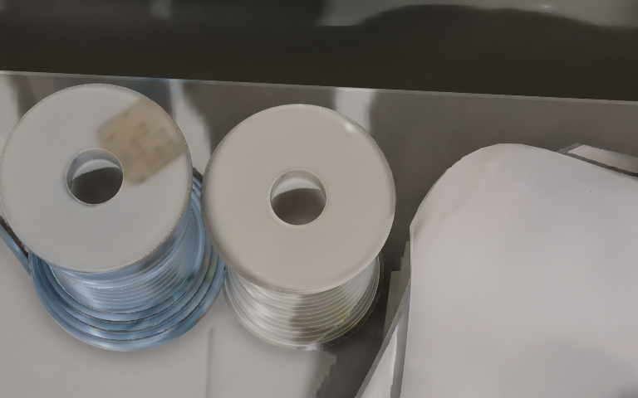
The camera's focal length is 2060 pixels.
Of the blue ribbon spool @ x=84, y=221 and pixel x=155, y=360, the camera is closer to the blue ribbon spool @ x=84, y=221.
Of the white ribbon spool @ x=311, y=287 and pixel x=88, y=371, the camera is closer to the white ribbon spool @ x=311, y=287.
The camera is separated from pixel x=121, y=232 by 22.1 inches.
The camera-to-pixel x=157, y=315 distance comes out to 25.3 inches.
